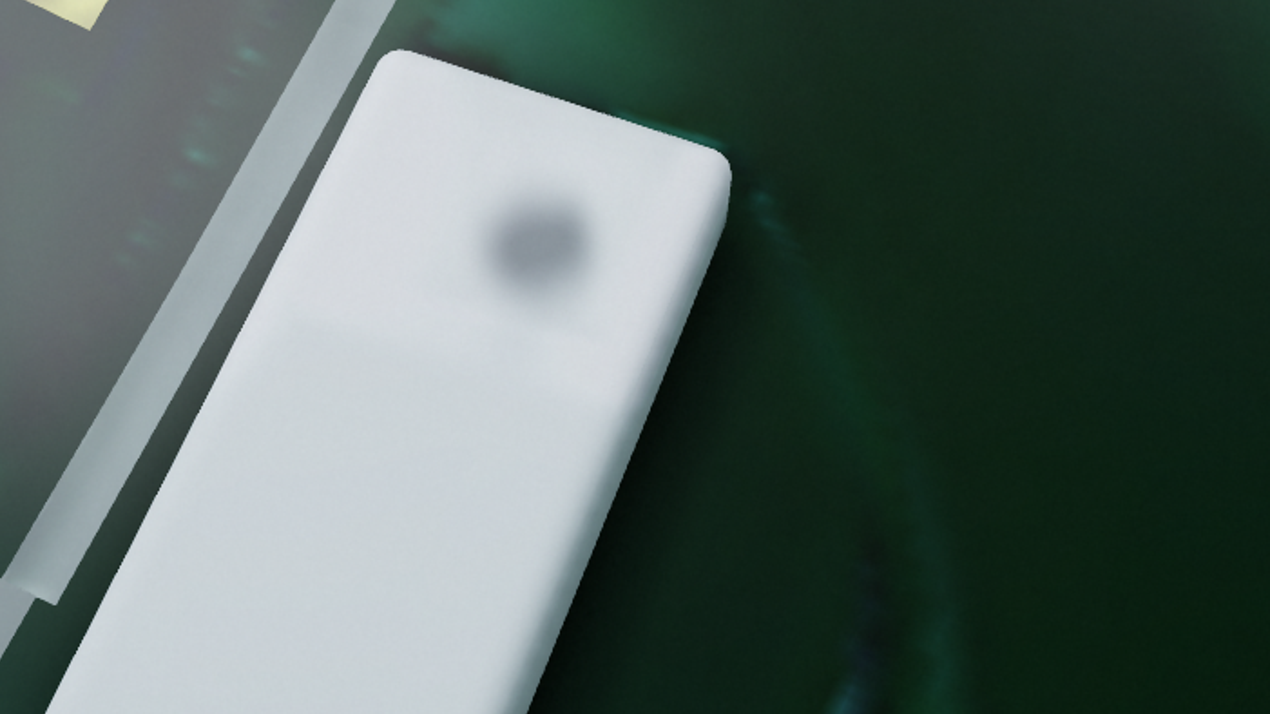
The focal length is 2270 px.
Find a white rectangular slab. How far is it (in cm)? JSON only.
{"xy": [348, 535], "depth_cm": 36.1}
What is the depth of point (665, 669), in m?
0.374
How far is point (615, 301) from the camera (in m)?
0.380
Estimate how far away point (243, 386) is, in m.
0.375
